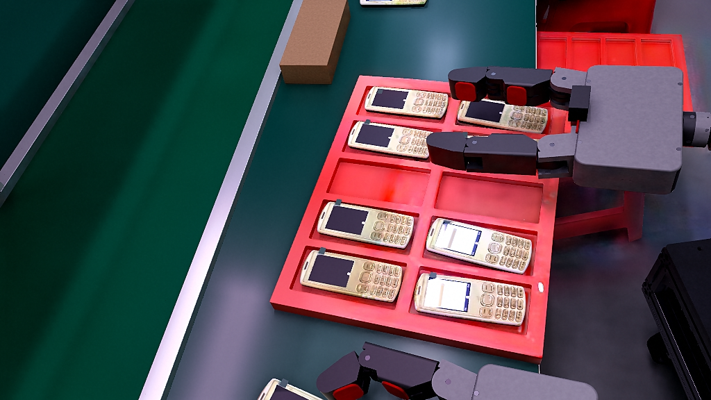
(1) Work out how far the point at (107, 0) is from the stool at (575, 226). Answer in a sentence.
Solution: The point at (107, 0) and the stool at (575, 226) are 50.9 in apart.
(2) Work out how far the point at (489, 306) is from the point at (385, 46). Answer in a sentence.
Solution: The point at (489, 306) and the point at (385, 46) are 22.1 in apart.
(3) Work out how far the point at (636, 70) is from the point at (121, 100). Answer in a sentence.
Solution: The point at (636, 70) and the point at (121, 100) are 34.6 in apart.
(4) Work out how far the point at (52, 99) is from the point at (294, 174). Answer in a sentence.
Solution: The point at (52, 99) and the point at (294, 174) are 21.2 in apart.
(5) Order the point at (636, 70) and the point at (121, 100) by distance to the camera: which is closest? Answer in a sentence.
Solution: Of the point at (636, 70) and the point at (121, 100), the camera is closer to the point at (636, 70).
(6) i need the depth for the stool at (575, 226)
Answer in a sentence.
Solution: The stool at (575, 226) lies at roughly 59.6 in from the camera.
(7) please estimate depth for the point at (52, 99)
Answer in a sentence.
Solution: The point at (52, 99) sits 42.4 in from the camera.
